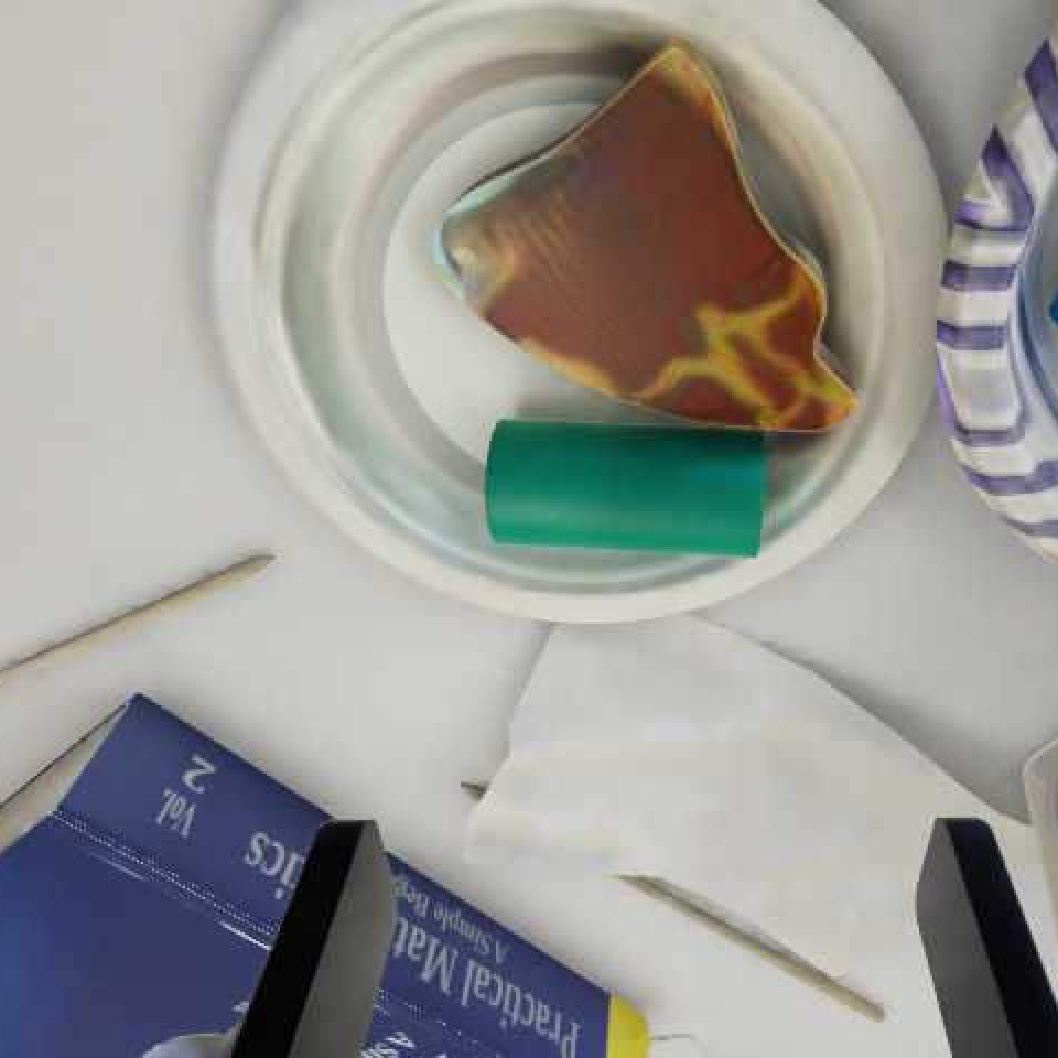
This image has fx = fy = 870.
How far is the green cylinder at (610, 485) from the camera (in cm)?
18.4
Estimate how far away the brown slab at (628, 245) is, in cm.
17.4
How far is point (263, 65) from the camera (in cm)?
15.2
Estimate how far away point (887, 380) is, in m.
0.185
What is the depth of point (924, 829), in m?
0.279
